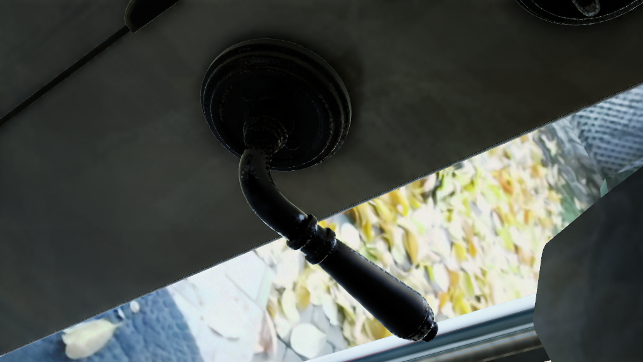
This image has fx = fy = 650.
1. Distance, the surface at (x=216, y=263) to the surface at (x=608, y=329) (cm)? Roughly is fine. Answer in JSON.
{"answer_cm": 33}
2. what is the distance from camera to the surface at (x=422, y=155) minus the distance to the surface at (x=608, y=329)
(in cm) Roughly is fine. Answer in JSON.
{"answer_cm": 24}
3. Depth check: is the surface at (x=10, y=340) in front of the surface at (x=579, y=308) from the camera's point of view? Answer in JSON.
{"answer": false}
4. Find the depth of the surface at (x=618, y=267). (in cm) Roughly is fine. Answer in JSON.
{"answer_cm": 6}
